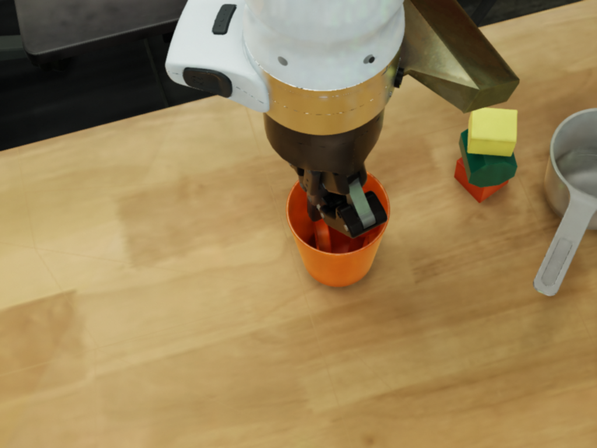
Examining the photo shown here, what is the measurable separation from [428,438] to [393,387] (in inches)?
1.81

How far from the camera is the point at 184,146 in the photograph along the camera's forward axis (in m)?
0.862

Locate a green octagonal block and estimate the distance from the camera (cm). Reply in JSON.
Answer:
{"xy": [483, 169], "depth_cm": 77.5}

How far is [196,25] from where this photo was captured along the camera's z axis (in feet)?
1.857

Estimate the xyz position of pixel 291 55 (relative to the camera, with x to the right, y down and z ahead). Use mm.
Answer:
(-3, -85, 505)

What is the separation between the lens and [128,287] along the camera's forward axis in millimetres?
805

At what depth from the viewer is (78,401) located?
763 mm

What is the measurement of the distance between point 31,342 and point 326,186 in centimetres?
28.9

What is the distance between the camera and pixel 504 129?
2.460 feet

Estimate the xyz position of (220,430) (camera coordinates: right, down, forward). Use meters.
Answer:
(-0.058, 0.155, 0.749)

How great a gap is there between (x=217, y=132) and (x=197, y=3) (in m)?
0.297

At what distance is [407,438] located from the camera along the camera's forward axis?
0.741 m

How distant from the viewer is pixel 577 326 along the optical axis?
2.545ft

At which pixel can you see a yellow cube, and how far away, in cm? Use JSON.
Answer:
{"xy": [502, 129], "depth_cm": 75.0}

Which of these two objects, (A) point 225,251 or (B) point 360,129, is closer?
(B) point 360,129

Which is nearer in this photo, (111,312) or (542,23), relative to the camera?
(111,312)

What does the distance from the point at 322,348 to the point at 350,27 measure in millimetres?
357

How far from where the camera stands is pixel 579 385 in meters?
0.755

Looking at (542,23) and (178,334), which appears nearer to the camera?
(178,334)
